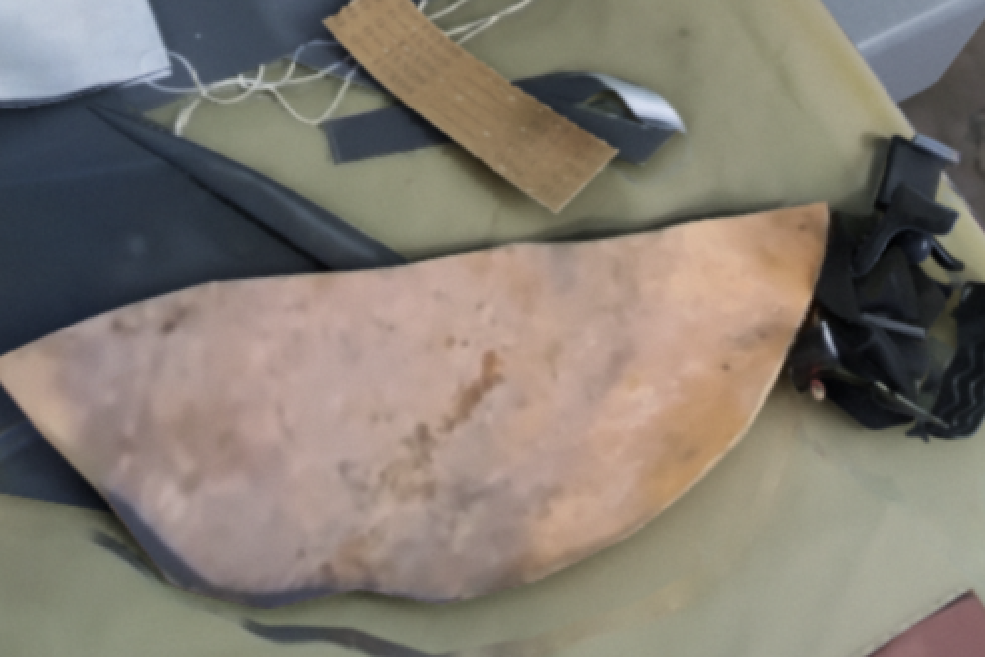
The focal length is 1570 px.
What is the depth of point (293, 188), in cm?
95.8
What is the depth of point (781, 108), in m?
1.057
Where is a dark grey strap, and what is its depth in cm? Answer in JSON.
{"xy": [627, 138], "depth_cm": 101.3}
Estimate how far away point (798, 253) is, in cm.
98.6
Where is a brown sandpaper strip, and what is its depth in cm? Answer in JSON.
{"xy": [522, 150], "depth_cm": 98.7}
